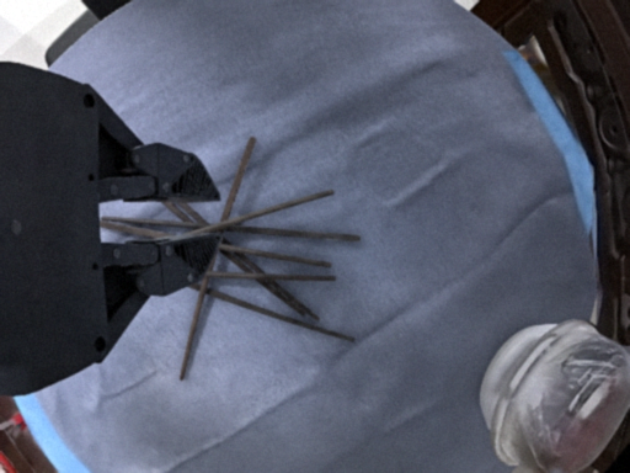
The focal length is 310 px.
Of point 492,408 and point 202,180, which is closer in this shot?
point 202,180

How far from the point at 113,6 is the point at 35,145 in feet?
1.810

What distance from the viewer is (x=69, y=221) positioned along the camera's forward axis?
61 mm

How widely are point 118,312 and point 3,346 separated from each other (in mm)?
64

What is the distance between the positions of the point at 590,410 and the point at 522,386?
0.078 m

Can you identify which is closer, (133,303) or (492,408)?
(133,303)

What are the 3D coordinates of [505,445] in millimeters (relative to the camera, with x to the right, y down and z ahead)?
(199, 218, 232)

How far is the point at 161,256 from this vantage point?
12.6 centimetres

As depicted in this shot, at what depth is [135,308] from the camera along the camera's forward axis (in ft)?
0.365

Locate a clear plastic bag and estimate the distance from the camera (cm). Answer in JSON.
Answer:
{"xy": [559, 416], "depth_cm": 18.3}

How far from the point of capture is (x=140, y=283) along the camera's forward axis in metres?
0.110

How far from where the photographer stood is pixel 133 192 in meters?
0.105

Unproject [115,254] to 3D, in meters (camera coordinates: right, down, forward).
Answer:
(-0.068, 0.006, 0.092)

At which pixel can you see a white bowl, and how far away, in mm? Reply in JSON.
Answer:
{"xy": [492, 398], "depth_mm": 264}

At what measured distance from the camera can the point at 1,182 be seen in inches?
1.58

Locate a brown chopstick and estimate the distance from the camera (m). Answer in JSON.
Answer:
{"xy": [238, 221], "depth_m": 0.250}

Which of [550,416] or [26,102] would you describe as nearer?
[26,102]

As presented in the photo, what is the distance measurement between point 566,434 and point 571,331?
0.350 ft

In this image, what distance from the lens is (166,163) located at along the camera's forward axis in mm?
129

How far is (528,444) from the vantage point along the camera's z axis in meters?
0.200
